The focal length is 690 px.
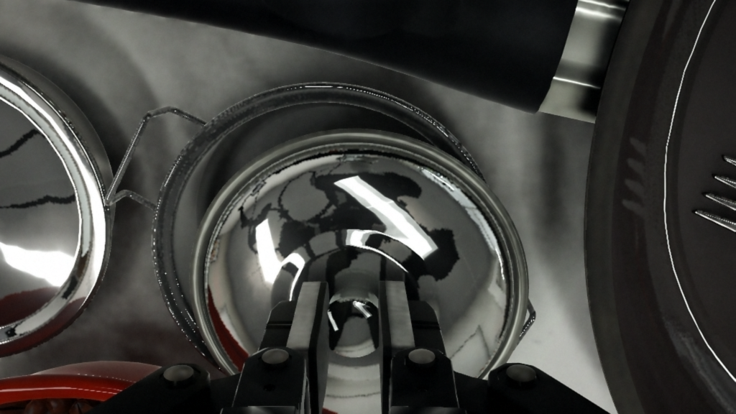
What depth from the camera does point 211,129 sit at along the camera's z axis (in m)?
0.186

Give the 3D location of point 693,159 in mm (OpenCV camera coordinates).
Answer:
(102, -15, 219)

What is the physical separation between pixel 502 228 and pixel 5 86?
0.462 ft

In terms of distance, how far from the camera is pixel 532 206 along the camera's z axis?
0.750 feet

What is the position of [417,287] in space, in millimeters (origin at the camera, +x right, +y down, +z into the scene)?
(13, 21, 183)

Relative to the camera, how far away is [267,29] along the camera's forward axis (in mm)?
141

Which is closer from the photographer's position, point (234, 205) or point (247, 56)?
point (234, 205)

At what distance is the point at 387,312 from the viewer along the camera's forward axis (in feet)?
0.523

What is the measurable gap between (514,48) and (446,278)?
0.062 meters

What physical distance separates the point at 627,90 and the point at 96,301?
18.5cm

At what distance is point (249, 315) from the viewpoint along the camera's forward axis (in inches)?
7.52

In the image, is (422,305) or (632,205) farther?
(632,205)

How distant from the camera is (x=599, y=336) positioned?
181 millimetres

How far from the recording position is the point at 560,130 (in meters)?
0.220

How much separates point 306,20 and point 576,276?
142mm

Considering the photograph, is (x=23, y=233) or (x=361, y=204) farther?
(x=23, y=233)

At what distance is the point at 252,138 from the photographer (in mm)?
221
